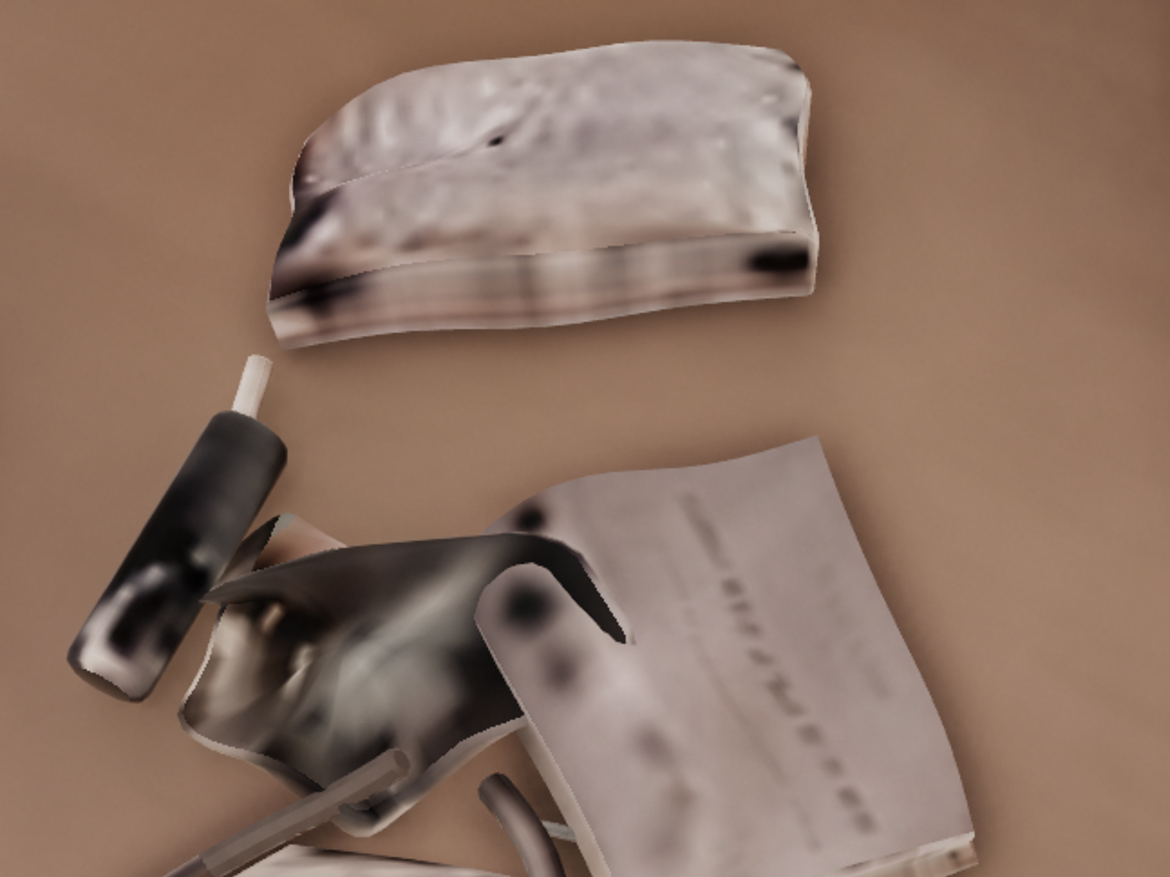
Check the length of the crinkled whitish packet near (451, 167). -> 0.114 metres
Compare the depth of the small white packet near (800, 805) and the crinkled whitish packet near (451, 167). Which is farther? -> the crinkled whitish packet
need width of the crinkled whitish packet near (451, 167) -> 0.061 metres
